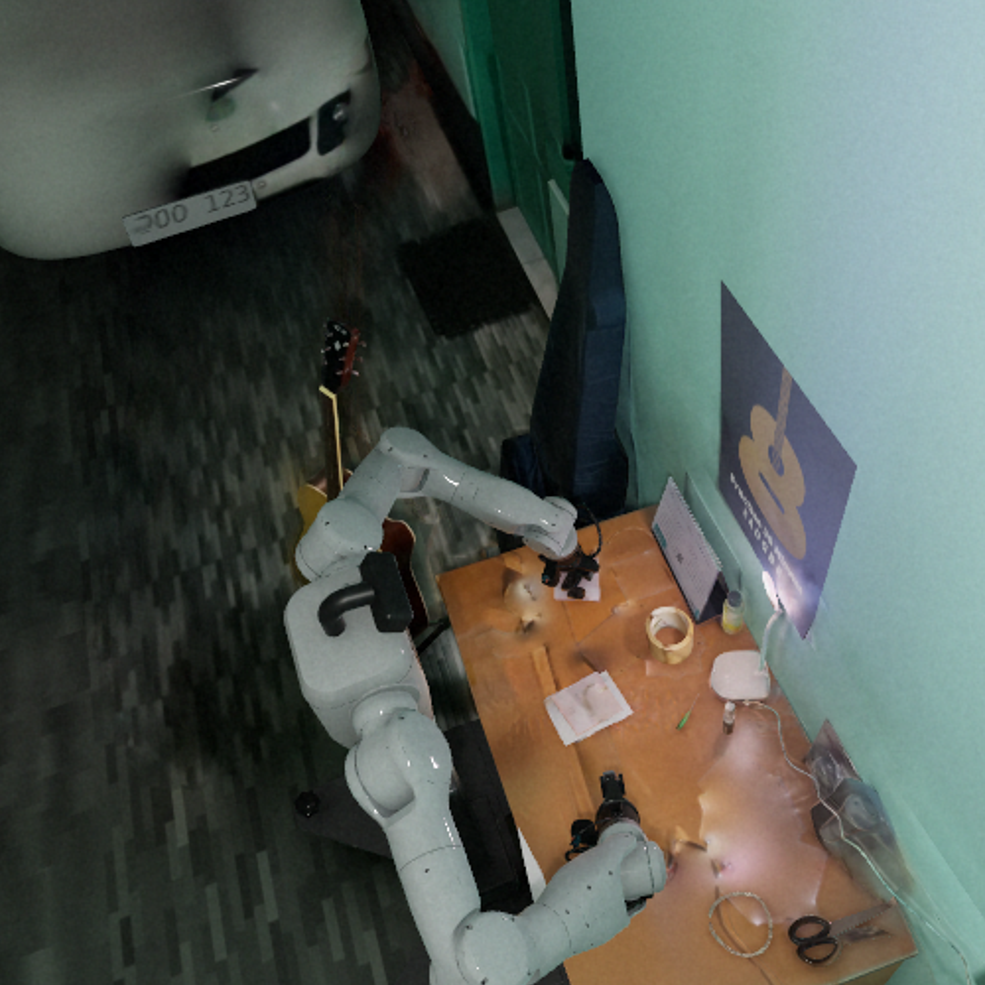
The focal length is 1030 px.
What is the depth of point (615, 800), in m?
1.695
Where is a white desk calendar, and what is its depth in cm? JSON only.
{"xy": [678, 525], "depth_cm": 212.8}
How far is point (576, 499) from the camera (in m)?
2.543
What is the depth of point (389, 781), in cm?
141.9
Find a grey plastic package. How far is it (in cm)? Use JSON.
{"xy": [863, 834], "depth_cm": 173.9}
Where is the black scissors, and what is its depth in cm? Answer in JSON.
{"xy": [867, 932], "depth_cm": 173.3}
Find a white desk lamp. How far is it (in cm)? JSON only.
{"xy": [733, 686], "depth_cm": 200.4}
